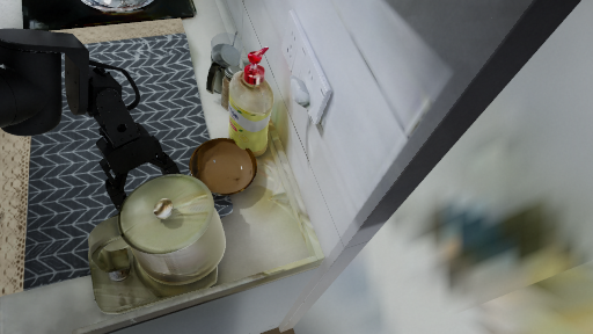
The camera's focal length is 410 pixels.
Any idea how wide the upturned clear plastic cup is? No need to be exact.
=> roughly 7 centimeters
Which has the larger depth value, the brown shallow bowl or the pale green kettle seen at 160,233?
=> the brown shallow bowl
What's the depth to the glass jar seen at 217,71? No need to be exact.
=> roughly 91 centimeters
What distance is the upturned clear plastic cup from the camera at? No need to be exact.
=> roughly 90 centimeters
